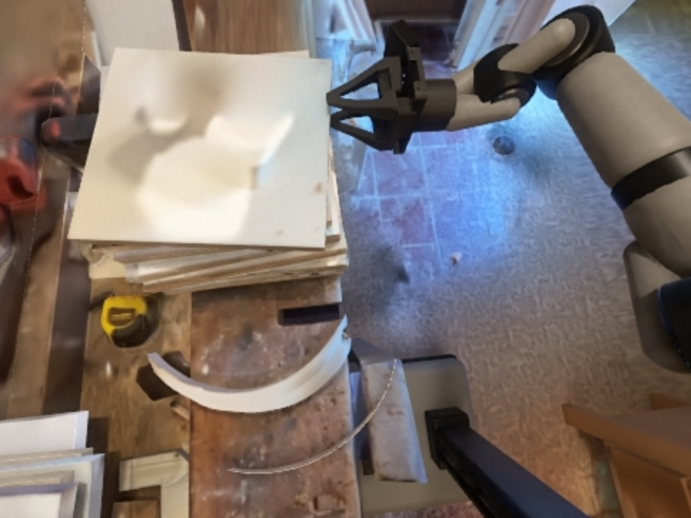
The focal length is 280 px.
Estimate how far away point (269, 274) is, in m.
0.386
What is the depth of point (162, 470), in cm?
41.1
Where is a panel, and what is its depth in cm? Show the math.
Location: (198, 162)
Edge pixels: (90, 145), (328, 154)
Size in the image = √((328 − 90)² + (154 − 145)²) = 238 px
Physical size ≈ 26.2 cm
Distance from the camera = focal length × physical size ÷ size in the image = 280 × 26.2 ÷ 238 = 30.8 cm
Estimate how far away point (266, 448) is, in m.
0.381
